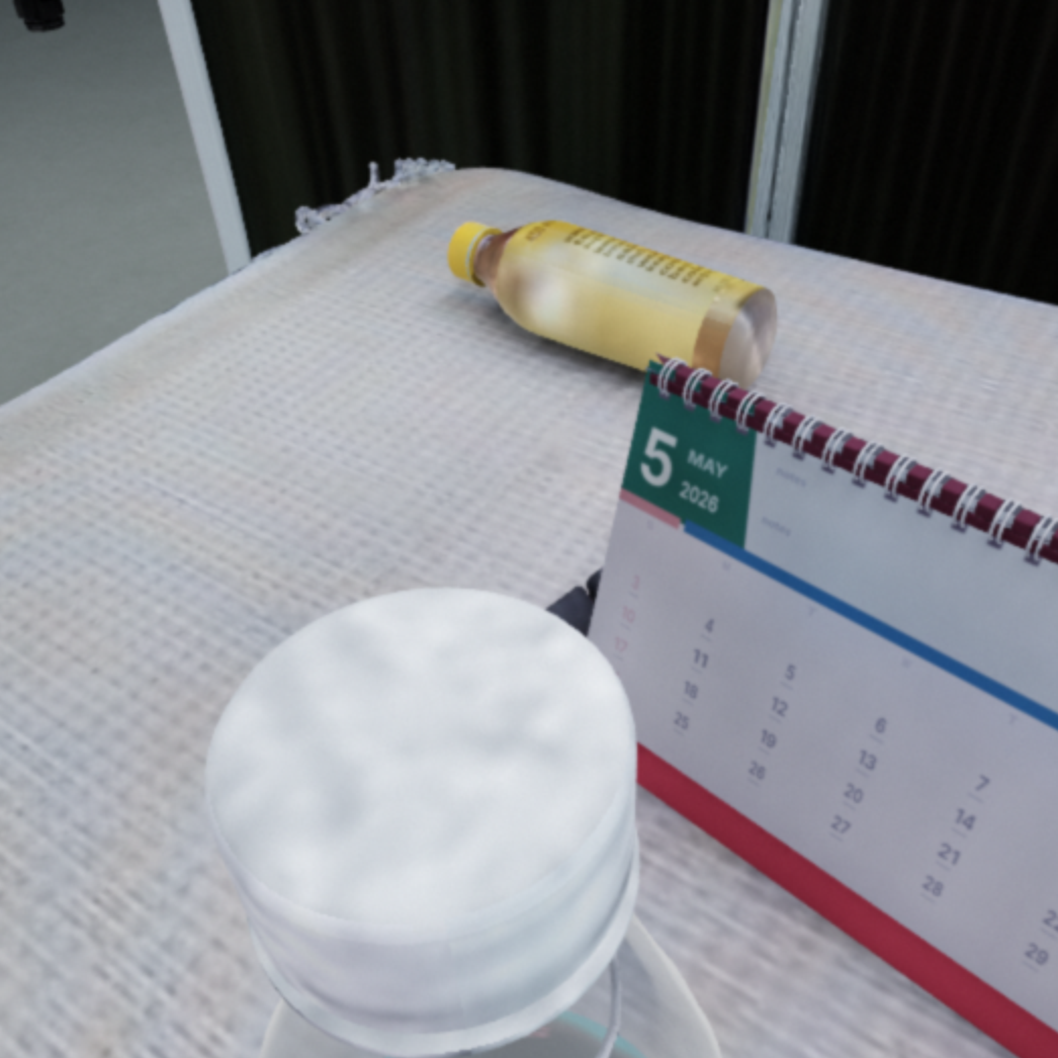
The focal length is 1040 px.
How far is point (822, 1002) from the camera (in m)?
0.29
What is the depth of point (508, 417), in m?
0.53
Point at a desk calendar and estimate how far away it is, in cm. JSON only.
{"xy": [830, 698], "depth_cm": 29.0}
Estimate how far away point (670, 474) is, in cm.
30.8
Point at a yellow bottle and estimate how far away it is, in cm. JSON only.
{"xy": [613, 322], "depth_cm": 52.2}
